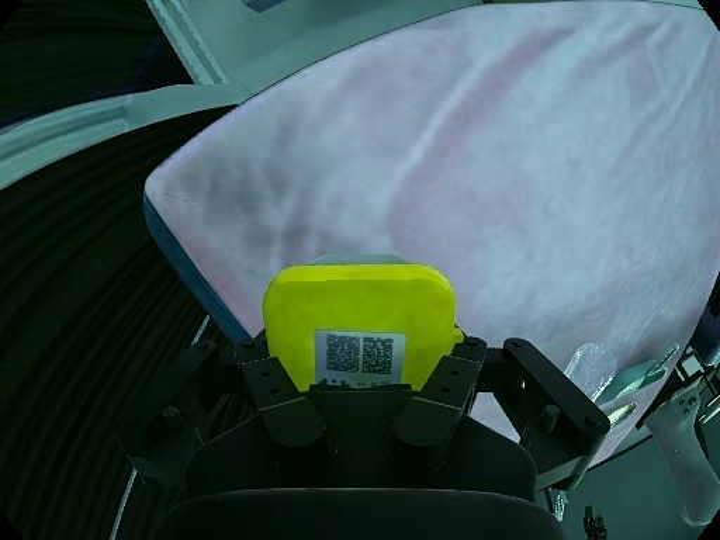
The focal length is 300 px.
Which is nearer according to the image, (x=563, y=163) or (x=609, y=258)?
(x=563, y=163)

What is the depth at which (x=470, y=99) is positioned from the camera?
0.16 meters

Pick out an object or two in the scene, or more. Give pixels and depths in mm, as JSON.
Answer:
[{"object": "green dustpan", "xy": [633, 380], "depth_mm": 308}]

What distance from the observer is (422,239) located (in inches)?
8.61

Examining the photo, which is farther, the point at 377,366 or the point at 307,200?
the point at 307,200

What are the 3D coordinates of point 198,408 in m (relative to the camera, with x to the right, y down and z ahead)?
(-0.055, 0.048, 0.084)

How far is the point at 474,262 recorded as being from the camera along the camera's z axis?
0.23 metres

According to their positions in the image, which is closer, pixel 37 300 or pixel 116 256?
pixel 37 300

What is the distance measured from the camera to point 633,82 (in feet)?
0.42

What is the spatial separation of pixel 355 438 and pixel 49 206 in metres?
0.39

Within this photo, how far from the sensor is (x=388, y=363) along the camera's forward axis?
9.6 centimetres

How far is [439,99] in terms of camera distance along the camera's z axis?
0.529 feet

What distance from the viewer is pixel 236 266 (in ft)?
0.75

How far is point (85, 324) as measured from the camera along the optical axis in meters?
0.26

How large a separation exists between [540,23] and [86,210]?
0.50 m

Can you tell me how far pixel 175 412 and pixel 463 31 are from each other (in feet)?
0.75

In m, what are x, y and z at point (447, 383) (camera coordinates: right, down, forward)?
(0.024, 0.031, 0.074)

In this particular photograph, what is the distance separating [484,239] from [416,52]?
0.473 feet
